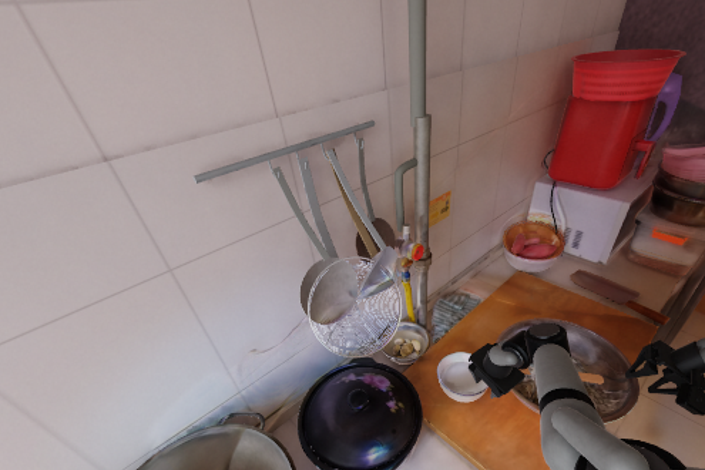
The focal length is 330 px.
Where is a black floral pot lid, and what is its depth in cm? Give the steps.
Location: (376, 406)
Edges: (305, 418), (416, 418)
Apparent span = 416 − 305 = 111 px
Actual span ≈ 24.9 cm
Distance from the camera = focal length × actual span ÷ apparent span = 330 × 24.9 ÷ 111 = 74.0 cm
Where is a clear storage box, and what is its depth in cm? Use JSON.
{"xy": [657, 247], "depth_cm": 116.0}
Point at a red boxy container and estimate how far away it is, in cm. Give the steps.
Location: (597, 161)
Edges: (598, 189), (602, 101)
Apparent span = √((602 − 598)² + (189 − 101)²) = 88 px
Actual span ≈ 27.8 cm
Distance from the camera = focal length × actual span ÷ apparent span = 330 × 27.8 ÷ 88 = 104.2 cm
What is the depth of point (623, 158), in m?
1.111
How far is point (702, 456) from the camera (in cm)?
140.5
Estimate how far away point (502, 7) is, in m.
0.812
